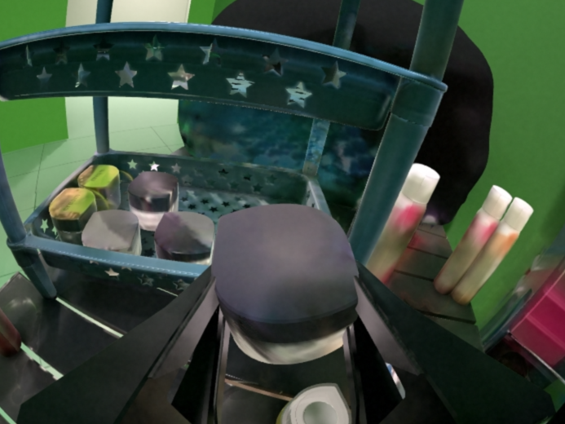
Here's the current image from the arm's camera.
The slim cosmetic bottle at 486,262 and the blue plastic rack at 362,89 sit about 27 cm from each other.
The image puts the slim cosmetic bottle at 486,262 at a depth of 27 cm.
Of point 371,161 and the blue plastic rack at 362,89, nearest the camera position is the blue plastic rack at 362,89.
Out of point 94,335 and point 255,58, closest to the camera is point 255,58.
